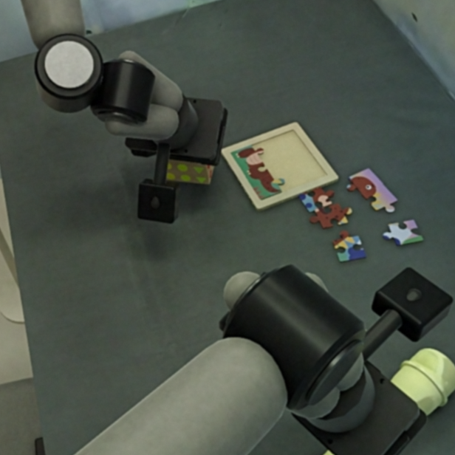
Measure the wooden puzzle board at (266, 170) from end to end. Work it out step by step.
Physical span ~ 11.0 cm
Edges: (238, 181), (318, 150)
Span in the image = sqrt((318 - 238)**2 + (181 - 150)**2) = 86 px
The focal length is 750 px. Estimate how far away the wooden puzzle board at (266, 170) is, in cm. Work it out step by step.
Distance from the camera = focal length * physical span / span in the image = 750 * 11.0 / 86 = 95.9 cm
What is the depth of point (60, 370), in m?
0.80
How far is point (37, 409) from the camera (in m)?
1.37
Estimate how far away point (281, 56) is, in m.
1.09
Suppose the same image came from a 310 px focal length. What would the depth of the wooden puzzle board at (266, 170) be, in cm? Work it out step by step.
Distance from the camera = focal length * physical span / span in the image = 310 * 11.0 / 86 = 39.7 cm
